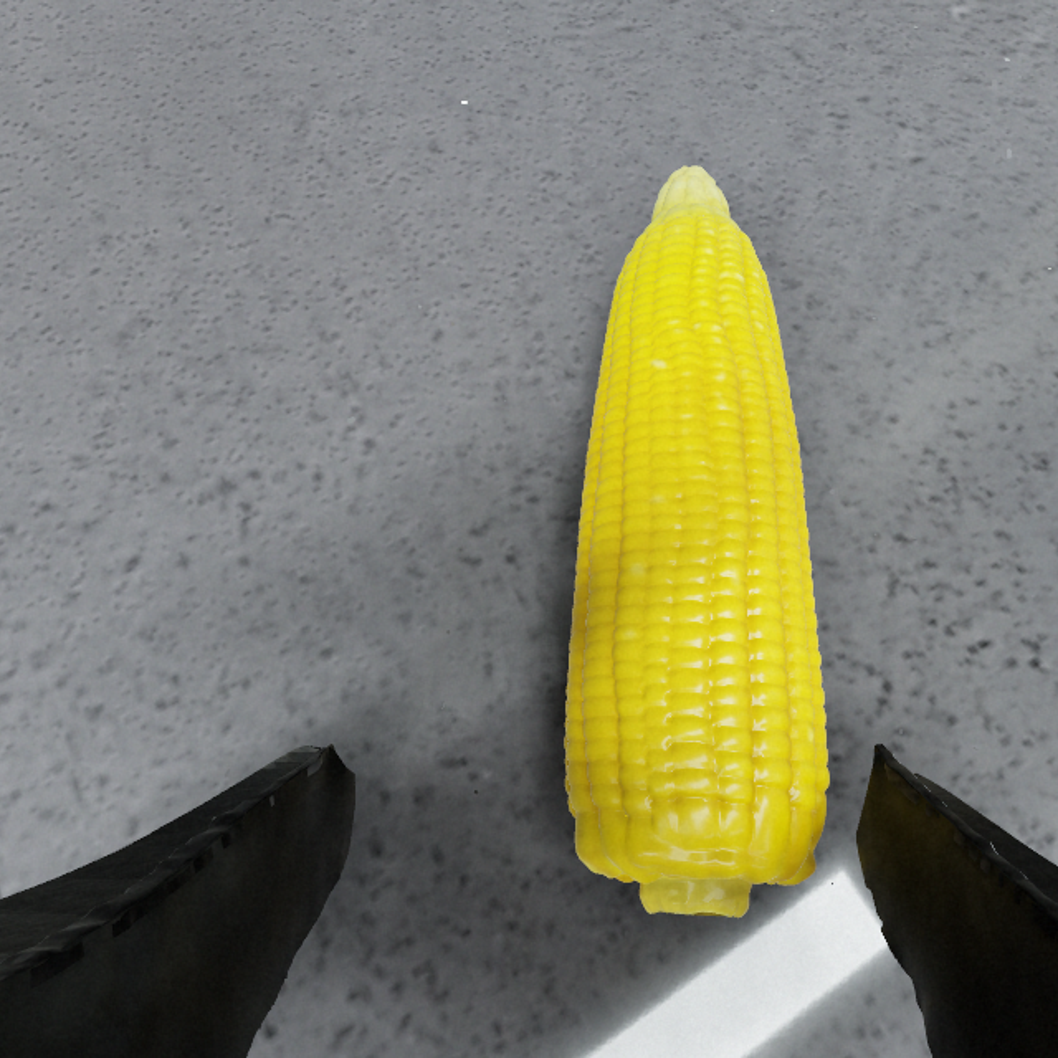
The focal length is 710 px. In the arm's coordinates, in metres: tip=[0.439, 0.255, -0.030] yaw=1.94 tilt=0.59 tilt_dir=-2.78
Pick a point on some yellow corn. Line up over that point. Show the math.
Yellow corn: pixel (686, 336)
Where the gripper would land: (607, 802)
Offset right in the picture ≈ 0.011 m
Offset up in the picture ≈ 0.086 m
Picture right, in the arm's axes = (cos(yaw), sin(yaw)) = (cos(1.94), sin(1.94)) = (-0.361, 0.933)
Picture up, in the arm's axes = (-sin(yaw), cos(yaw)) = (-0.933, -0.361)
Move = offset right × picture right + offset up × picture up = 0.011 × (-0.361, 0.933) + 0.086 × (-0.933, -0.361) = (-0.084, -0.021) m
Target = tip + move = (0.439, 0.255) + (-0.084, -0.021) = (0.355, 0.234) m
Distance to move = √((-0.084)² + (-0.021)²) = 0.087 m
Lined up already (within 0.02 m)? 0.087 ≥ 0.02, so no
